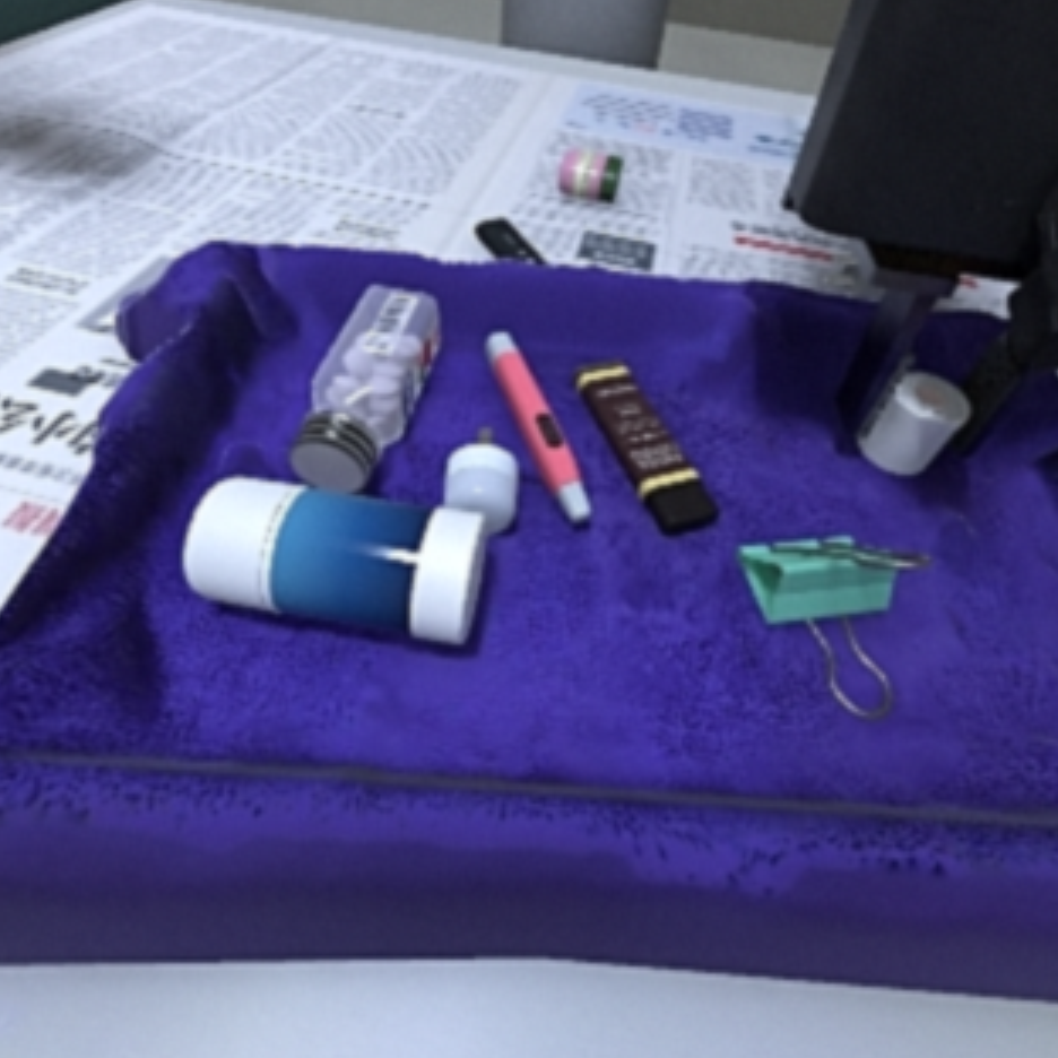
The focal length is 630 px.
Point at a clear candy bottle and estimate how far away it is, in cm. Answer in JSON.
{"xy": [381, 337], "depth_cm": 23.0}
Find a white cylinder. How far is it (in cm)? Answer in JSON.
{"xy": [924, 435], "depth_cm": 23.2}
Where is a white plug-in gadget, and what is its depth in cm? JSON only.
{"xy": [469, 476], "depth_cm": 19.8}
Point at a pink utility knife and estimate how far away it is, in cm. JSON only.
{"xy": [506, 371], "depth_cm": 24.7}
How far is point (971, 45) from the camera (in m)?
0.149
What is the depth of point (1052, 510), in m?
0.224
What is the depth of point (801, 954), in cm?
13.6
